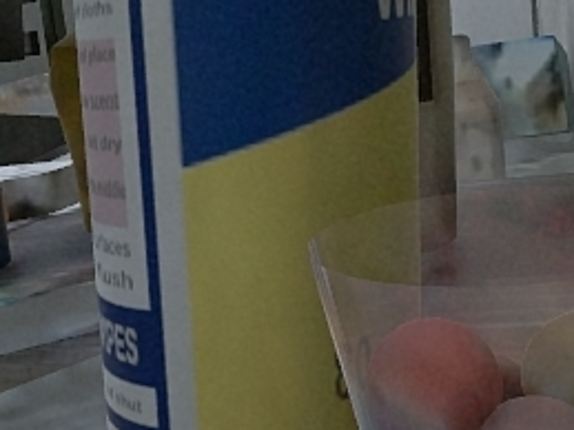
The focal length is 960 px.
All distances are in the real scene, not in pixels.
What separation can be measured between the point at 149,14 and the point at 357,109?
63 millimetres

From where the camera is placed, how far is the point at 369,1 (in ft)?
0.881

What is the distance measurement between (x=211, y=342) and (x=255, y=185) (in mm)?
45

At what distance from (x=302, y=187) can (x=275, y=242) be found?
0.055ft

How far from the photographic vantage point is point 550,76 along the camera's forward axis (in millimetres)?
1040

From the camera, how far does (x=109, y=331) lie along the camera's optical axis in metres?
0.287

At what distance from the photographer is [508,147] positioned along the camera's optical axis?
3.711 ft

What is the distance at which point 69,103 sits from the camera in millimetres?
668

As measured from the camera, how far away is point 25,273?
2.005ft

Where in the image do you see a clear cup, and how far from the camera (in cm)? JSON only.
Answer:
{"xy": [566, 295], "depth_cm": 17.4}

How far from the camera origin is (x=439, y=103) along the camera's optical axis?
1.753 ft

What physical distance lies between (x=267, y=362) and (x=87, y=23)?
0.108 metres

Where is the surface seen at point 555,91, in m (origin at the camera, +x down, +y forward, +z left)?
(-0.136, 1.044, -0.297)

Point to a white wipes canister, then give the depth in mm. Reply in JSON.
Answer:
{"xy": [236, 386], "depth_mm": 267}

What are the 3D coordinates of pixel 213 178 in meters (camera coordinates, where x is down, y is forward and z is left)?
(-0.010, 0.259, 0.020)

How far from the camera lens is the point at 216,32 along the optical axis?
25.3cm
